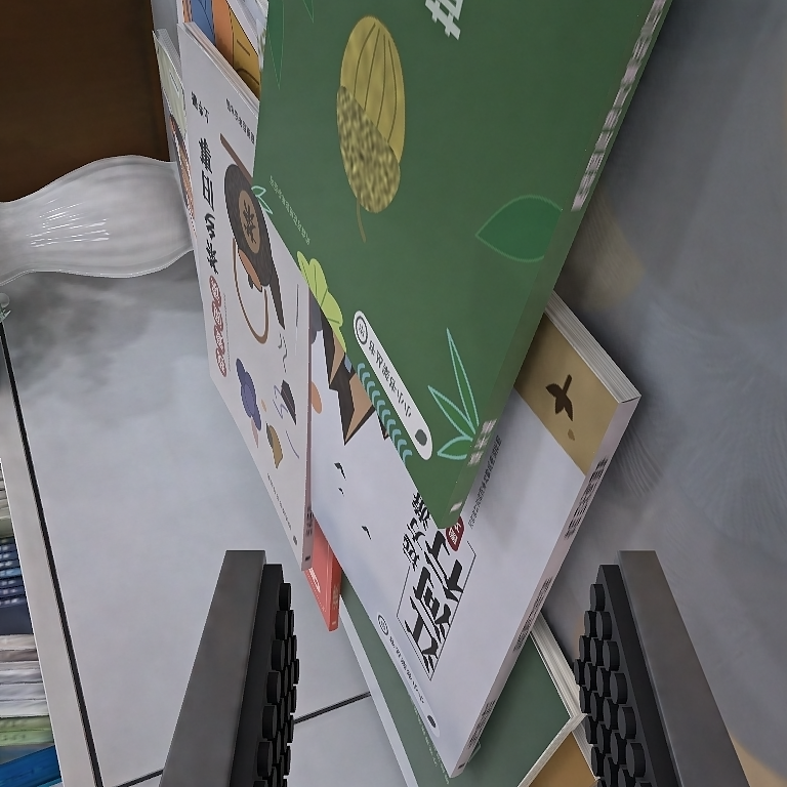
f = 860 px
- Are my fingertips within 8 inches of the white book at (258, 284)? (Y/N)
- N
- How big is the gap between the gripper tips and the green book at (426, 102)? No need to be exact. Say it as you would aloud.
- Five inches
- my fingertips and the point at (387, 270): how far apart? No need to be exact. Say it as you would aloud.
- Six inches
